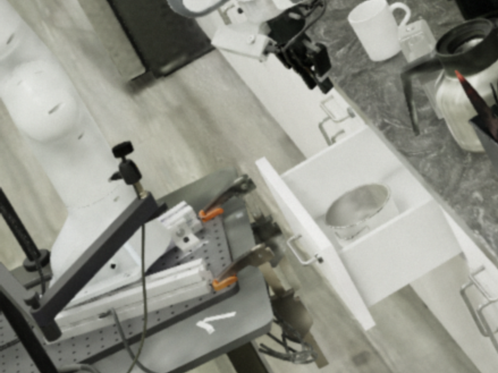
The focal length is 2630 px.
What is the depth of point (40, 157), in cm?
419.8
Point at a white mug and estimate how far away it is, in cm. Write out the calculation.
Pixel: (382, 40)
Edge pixels: (359, 39), (410, 10)
Apparent size = √((410 - 359)² + (39 - 10)²) = 59 px
Actual size ≈ 9.9 cm
Depth = focal length × actual size / apparent size = 2630 × 9.9 / 59 = 441.3 cm
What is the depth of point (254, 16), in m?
4.206
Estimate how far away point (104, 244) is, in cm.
364.0
